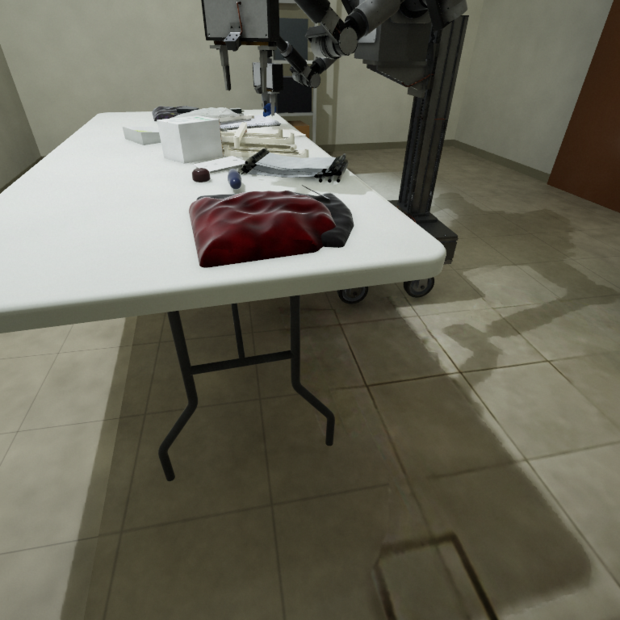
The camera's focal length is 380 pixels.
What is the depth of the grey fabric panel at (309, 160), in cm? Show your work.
Physical size ≈ 25.1 cm
Endpoints: (250, 156), (342, 163)
Apparent size = √((342 - 250)² + (163 - 156)²) = 92 px
Distance = focal length · physical size / apparent size = 380 · 25.1 / 92 = 103.7 cm
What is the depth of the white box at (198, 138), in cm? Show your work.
Physical size ≈ 17.6 cm
Endpoints: (161, 142), (221, 136)
Apparent size = √((221 - 161)² + (142 - 136)²) = 60 px
Distance = focal length · physical size / apparent size = 380 · 17.6 / 60 = 111.5 cm
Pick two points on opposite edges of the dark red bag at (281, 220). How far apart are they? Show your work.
Physical size ≈ 31.7 cm
Endpoints: (193, 233), (350, 211)
Apparent size = √((350 - 193)² + (233 - 211)²) = 159 px
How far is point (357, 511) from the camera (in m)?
1.072
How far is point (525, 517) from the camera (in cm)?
106.6
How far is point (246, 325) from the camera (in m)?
1.768
